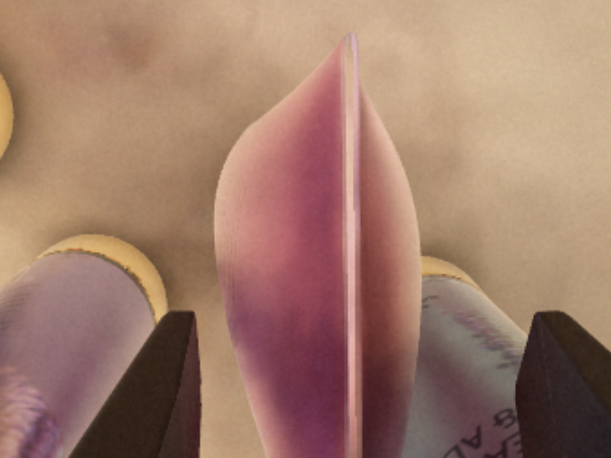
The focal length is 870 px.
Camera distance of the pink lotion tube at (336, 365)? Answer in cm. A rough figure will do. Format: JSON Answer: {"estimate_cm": 9}
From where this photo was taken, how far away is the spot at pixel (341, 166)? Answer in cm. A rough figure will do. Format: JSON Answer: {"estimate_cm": 9}
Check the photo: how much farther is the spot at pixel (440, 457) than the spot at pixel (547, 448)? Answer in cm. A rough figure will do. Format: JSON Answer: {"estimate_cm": 8}
